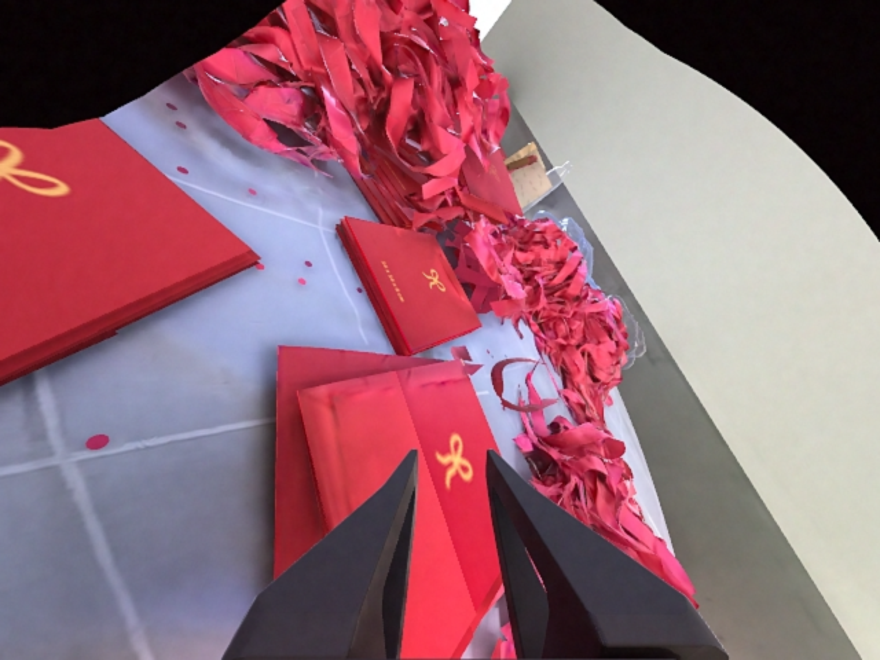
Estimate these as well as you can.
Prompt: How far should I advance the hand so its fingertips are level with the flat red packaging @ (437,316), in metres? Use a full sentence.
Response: Ignoring sideways offset, the flat red packaging @ (437,316) is ahead of the fingertips along the gripper's pointing direction by 0.17 m.

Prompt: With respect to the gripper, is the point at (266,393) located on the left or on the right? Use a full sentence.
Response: Measured against the claw, the point at (266,393) lies left.

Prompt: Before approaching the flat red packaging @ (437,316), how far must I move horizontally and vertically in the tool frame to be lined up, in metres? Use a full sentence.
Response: The in-plane displacement from the gripper axis to the flat red packaging @ (437,316) amounts to 0.01 m left and 0.03 m up.

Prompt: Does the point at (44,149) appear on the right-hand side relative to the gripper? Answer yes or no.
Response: No.

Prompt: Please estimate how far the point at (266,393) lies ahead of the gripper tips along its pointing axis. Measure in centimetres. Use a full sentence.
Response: The axial distance from the jaws to the point at (266,393) is 4 cm.

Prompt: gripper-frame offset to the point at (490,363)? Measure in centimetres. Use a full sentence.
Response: The TCP reaches the point at (490,363) after a tool-frame translation of 6 cm right, 5 cm down and 22 cm forward.

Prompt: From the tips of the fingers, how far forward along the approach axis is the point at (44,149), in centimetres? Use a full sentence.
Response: To be level with the point at (44,149), the gripper must still advance 4 cm.

